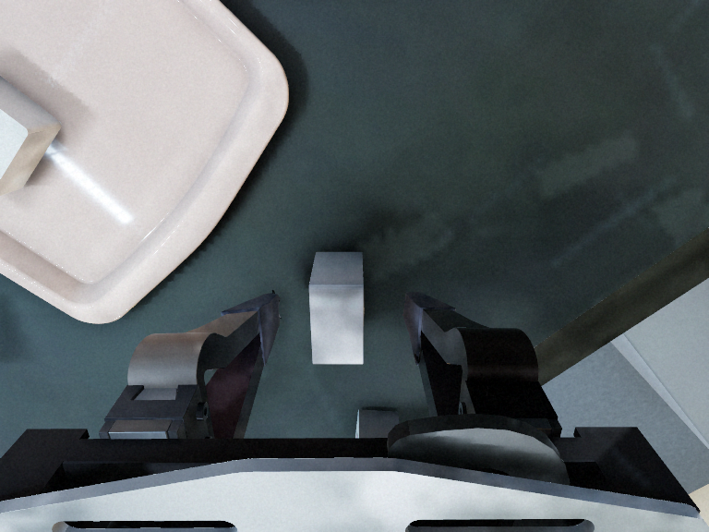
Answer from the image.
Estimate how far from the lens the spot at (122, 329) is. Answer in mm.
228

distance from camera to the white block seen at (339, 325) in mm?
185

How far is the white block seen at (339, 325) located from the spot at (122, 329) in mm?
117

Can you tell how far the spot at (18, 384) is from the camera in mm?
242

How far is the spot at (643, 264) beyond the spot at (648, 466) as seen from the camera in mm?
113

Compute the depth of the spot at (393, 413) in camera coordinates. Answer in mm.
246

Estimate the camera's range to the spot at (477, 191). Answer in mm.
200

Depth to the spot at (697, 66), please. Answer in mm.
180

